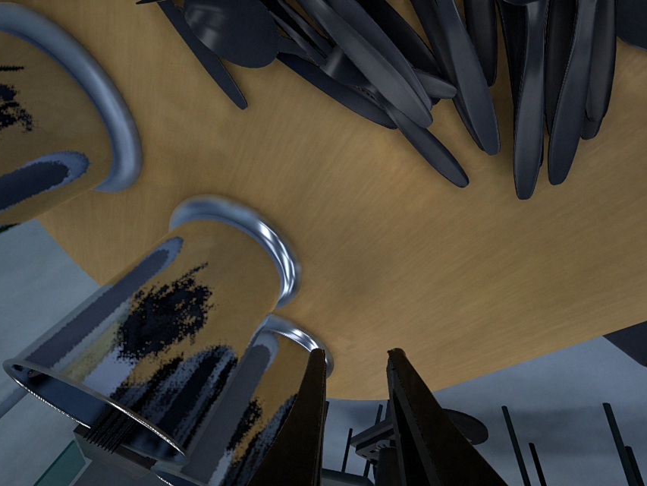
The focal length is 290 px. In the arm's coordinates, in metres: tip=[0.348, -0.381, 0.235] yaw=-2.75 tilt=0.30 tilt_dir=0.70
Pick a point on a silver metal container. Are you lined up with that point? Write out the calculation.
Silver metal container: at (114, 350)
Where the gripper would land: (397, 193)
Error right in the image ≈ -0.137 m
Error up in the image ≈ -0.044 m
Image right, in the arm's axes = (cos(yaw), sin(yaw)) = (cos(-2.75), sin(-2.75)) = (-0.924, -0.382)
Image up, in the arm's axes = (-sin(yaw), cos(yaw)) = (0.382, -0.924)
Move = error right * image right + error up * image up = -0.137 * (-0.924, -0.382) + (-0.044) * (0.382, -0.924) = (0.110, 0.093) m
New position = tip + move = (0.348, -0.381) + (0.110, 0.093) = (0.458, -0.288) m
Length of the move = sqrt(0.110^2 + 0.093^2) = 0.144 m
Lined up (within 0.02 m)? 0.144 >= 0.02, so no
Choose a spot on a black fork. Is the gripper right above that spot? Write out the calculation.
Black fork: at (344, 71)
Where the gripper would land: (397, 193)
Error right in the image ≈ -0.035 m
Error up in the image ≈ 0.082 m
Image right, in the arm's axes = (cos(yaw), sin(yaw)) = (cos(-2.75), sin(-2.75)) = (-0.924, -0.382)
Image up, in the arm's axes = (-sin(yaw), cos(yaw)) = (0.382, -0.924)
Move = error right * image right + error up * image up = -0.035 * (-0.924, -0.382) + 0.082 * (0.382, -0.924) = (0.064, -0.062) m
New position = tip + move = (0.348, -0.381) + (0.064, -0.062) = (0.412, -0.443) m
Length of the move = sqrt(0.064^2 + (-0.062)^2) = 0.089 m
Lined up (within 0.02 m)? 0.089 >= 0.02, so no
